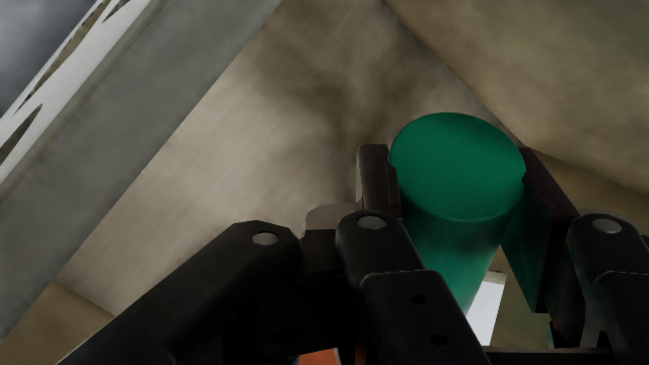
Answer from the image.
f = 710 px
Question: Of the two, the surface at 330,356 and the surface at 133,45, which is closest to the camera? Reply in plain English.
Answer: Pretty sure it's the surface at 133,45.

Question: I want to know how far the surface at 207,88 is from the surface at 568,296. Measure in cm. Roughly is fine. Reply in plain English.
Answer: Somewhere around 9 centimetres.

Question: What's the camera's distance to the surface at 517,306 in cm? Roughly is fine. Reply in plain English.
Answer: Its depth is about 20 centimetres.

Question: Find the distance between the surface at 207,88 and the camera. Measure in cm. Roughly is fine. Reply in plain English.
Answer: 7 centimetres.

